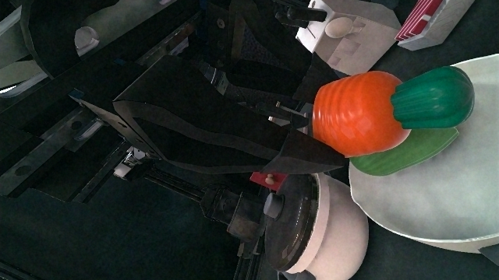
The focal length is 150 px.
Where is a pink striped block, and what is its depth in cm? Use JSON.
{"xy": [443, 15], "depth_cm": 14.0}
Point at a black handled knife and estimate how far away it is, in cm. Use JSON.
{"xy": [305, 12], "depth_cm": 19.3}
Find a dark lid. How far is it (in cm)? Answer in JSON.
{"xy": [283, 236], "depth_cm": 14.1}
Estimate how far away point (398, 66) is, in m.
0.192
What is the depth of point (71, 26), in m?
0.047
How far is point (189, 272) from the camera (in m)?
0.481
